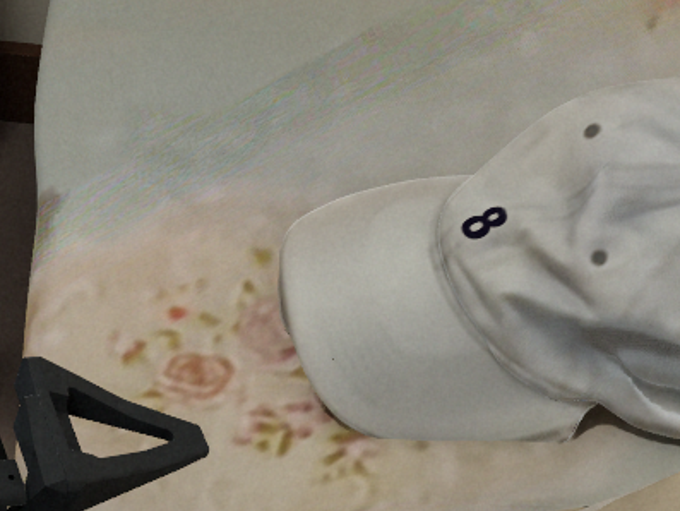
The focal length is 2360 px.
Tell me the distance between the white cap at pixel (x=548, y=266) and point (x=381, y=129).
A: 103mm B: 206mm
B
For this image, determine the depth of the white cap at pixel (x=548, y=266).
A: 1092mm B: 322mm C: 593mm
A
Let me know the depth of point (x=300, y=35).
A: 1319mm B: 698mm
A
dist point (x=603, y=240) to point (x=300, y=35)?
A: 462mm B: 304mm
B
what is distance of point (x=101, y=270) to the camera
A: 1187mm B: 1934mm
A
